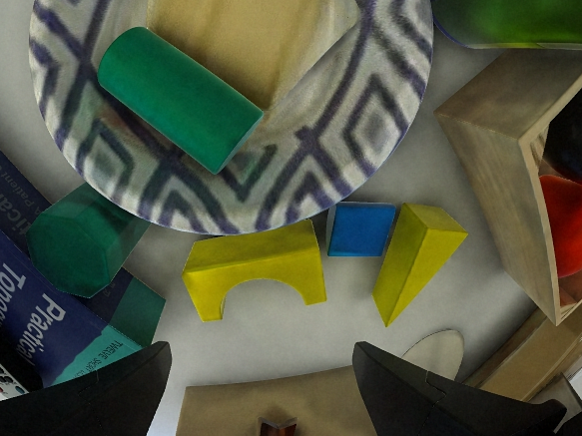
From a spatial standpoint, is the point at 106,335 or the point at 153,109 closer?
the point at 153,109

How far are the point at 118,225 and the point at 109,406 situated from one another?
69 millimetres

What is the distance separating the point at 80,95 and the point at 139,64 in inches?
1.22

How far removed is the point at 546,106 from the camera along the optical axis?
0.078 m

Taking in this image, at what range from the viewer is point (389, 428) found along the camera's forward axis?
0.258ft

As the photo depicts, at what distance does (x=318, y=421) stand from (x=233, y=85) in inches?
7.74

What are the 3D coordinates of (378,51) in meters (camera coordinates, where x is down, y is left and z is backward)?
(-0.061, -0.034, -0.102)

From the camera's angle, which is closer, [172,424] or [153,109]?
[153,109]

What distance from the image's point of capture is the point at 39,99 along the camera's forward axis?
0.084 metres

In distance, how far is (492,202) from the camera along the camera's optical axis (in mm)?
137

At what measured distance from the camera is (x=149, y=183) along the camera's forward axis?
109 mm

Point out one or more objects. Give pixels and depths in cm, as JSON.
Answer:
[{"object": "blue block", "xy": [368, 237], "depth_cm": 14.6}, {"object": "green block", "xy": [152, 79], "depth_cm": 9.1}, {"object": "yellow block", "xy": [231, 255], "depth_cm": 13.6}]

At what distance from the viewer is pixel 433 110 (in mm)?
136

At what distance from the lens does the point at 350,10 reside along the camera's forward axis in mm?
101

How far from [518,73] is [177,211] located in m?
0.154

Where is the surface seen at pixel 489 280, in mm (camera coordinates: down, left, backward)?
(45, -140, -188)

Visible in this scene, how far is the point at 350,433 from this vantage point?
16.0 cm

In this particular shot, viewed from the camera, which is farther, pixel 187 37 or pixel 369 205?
pixel 369 205
